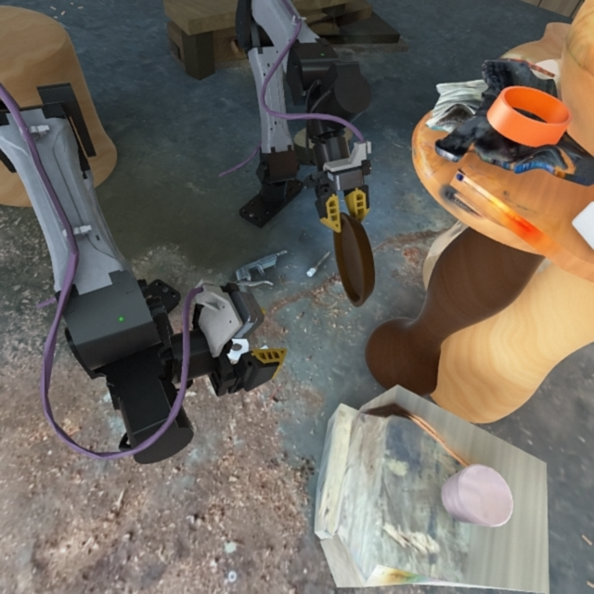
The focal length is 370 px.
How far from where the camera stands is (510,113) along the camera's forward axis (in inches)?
12.27

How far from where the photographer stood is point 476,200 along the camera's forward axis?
33.7 cm

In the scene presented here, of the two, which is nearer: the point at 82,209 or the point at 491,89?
the point at 82,209

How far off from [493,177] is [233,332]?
0.958 feet

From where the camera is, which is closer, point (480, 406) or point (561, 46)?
point (480, 406)

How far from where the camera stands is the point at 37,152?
1.068 feet

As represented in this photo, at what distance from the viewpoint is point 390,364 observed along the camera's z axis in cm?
68.8

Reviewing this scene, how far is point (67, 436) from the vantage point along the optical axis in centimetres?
30.4

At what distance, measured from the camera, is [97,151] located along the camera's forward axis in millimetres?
902

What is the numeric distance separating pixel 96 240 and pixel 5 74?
0.589 metres

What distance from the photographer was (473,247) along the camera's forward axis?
17.85 inches

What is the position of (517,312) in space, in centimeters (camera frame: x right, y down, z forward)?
(34.2, 2.4, 57.0)

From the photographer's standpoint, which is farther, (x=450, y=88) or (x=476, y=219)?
(x=450, y=88)

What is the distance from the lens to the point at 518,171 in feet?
1.014

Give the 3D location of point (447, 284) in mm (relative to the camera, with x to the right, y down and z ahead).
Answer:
(204, -17, 497)

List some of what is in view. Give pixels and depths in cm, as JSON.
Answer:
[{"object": "wooden dish", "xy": [352, 250], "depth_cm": 63.0}, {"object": "small pale pink cylinder", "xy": [476, 490], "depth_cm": 39.3}, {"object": "gray block", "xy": [396, 443], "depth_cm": 46.4}, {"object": "orange ring", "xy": [535, 97], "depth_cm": 34.1}]

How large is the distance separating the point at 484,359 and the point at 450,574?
0.334 metres

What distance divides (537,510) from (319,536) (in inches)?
11.80
